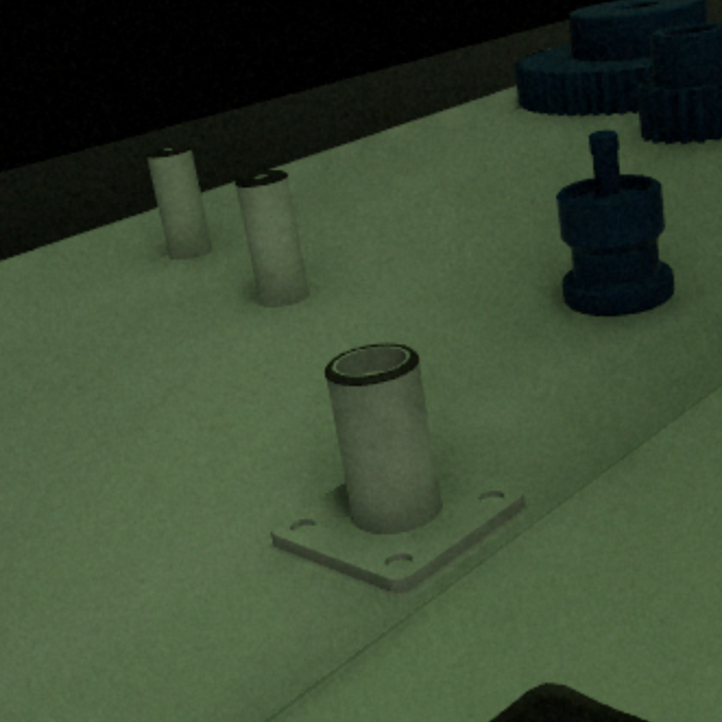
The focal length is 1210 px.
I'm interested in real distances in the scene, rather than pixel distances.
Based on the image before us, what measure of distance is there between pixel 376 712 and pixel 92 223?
0.221 m

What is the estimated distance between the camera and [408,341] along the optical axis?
158 mm

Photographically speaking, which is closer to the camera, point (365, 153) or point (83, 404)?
point (83, 404)

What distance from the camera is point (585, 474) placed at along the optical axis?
11.6 centimetres

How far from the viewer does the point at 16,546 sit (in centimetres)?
12.3

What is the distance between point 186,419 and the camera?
0.478 feet

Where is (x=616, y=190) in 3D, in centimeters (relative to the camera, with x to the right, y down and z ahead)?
(3.3, -2.2, 15.3)

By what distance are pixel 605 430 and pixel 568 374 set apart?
0.016 m

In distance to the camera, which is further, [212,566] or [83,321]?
[83,321]

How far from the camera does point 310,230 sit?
0.718 ft

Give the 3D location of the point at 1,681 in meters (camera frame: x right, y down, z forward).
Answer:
(-0.029, 0.026, 0.101)

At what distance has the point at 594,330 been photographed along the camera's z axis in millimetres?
151

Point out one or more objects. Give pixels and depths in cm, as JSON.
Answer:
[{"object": "small blue gear", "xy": [681, 86], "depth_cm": 23.3}, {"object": "small blue peg", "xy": [622, 232], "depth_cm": 14.9}]

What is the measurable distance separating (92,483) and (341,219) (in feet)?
0.329

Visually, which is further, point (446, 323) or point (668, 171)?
point (668, 171)

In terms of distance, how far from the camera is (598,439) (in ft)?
0.402

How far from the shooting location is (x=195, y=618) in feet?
0.344

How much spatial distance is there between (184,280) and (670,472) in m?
0.121
